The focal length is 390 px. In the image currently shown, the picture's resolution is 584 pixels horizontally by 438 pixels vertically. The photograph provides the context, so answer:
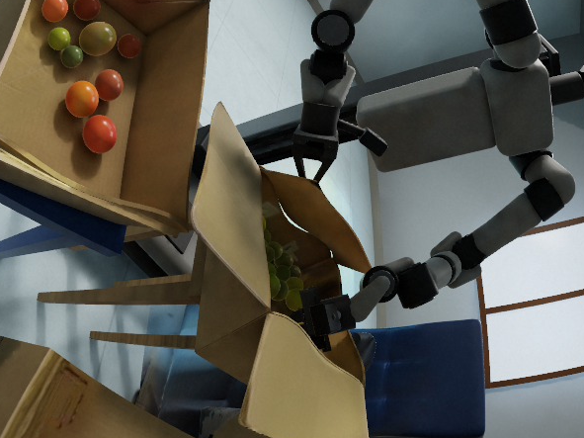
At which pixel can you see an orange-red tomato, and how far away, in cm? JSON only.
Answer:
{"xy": [50, 9], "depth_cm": 39.9}

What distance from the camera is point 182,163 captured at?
49.0cm

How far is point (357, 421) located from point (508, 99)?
24.03 inches

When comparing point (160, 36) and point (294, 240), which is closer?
point (160, 36)

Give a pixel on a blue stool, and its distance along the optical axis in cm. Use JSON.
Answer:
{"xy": [58, 235], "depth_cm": 53.5}

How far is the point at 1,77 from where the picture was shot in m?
0.360

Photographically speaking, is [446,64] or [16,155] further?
[446,64]

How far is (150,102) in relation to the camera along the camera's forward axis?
1.824ft

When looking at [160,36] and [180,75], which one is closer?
[180,75]

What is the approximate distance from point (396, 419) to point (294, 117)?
953mm

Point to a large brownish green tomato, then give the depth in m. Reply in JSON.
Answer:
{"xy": [89, 37], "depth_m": 0.451}

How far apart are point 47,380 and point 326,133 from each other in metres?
0.477

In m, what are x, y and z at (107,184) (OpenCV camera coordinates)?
(-0.261, -0.047, 0.505)

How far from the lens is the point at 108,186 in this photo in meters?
0.506

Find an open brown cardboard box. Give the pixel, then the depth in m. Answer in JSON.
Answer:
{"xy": [301, 413], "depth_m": 0.406}

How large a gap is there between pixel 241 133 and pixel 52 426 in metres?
0.884

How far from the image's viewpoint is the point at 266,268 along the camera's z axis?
17.65 inches

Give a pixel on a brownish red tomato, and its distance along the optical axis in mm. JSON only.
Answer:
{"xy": [107, 82], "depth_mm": 477}

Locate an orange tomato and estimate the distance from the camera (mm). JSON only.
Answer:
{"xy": [81, 92], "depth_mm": 433}

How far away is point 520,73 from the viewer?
59.9cm

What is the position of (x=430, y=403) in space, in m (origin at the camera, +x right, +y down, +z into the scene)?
(0.439, 0.586, 1.082)

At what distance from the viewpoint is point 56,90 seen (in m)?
0.438

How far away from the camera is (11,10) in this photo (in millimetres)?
274
